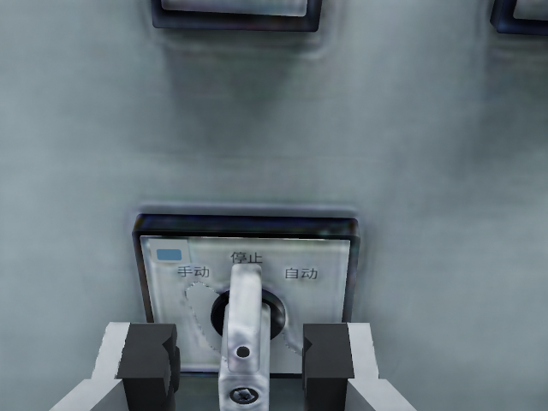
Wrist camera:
How far does pixel [477, 383] lie from the point of view of this shot? Give it in mm. -> 173 millimeters
Would moving the gripper 28 millimeters in its pointing direction leave it still before pixel [363, 95]? -> no
How far does the hand have to reach forward to get level with pixel [436, 358]? Give it in mm. -> 12 millimeters
What lateral offset do the fingertips have to make up to be aligned with pixel [436, 358]? Give it in mm. -> right: 51 millimeters
